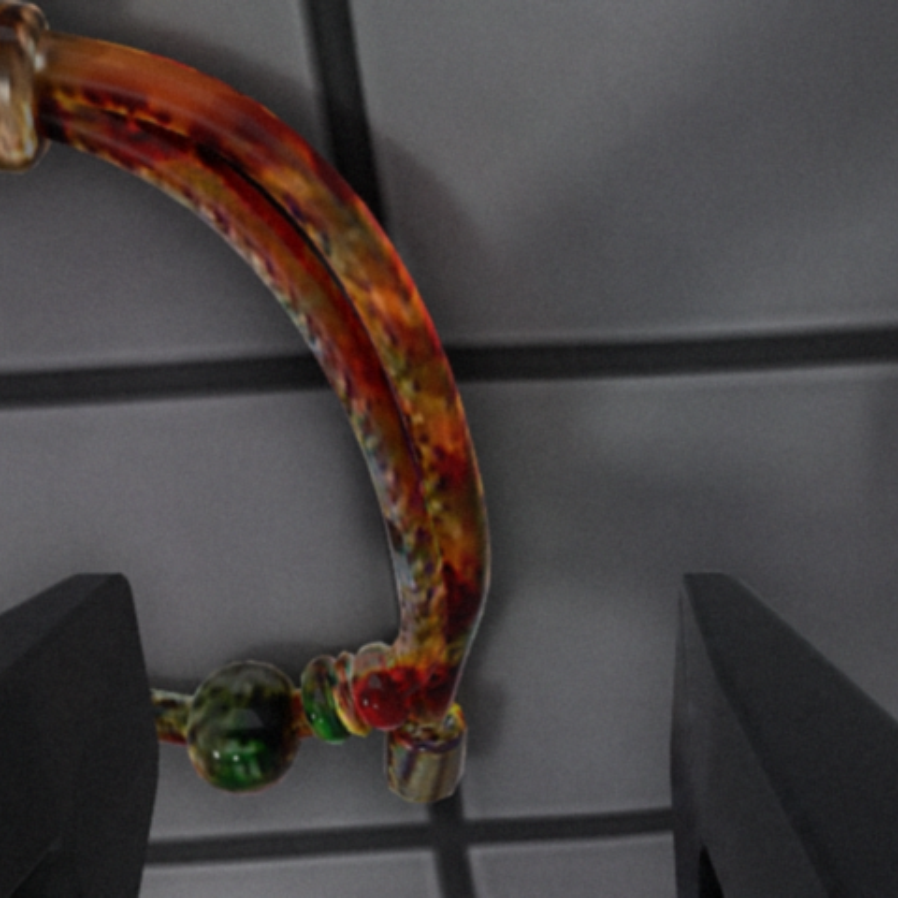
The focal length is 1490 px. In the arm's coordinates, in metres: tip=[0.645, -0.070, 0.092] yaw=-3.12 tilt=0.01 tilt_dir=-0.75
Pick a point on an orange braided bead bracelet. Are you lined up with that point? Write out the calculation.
Orange braided bead bracelet: at (146, 111)
Where the gripper would land: (423, 558)
Offset right in the picture ≈ -0.013 m
Offset up in the picture ≈ 0.028 m
Picture right, in the arm's axes = (cos(yaw), sin(yaw)) = (cos(-3.12), sin(-3.12)) = (-1.000, -0.022)
Picture up, in the arm's axes = (-sin(yaw), cos(yaw)) = (0.022, -1.000)
Move = offset right · picture right + offset up · picture up = -0.013 · (-1.000, -0.022) + 0.028 · (0.022, -1.000) = (0.014, -0.028) m
Target = tip + move = (0.645, -0.070) + (0.014, -0.028) = (0.659, -0.098) m
Length of the move = √(0.014² + (-0.028)²) = 0.031 m
Lined up (within 0.02 m)? 0.031 ≥ 0.02, so no
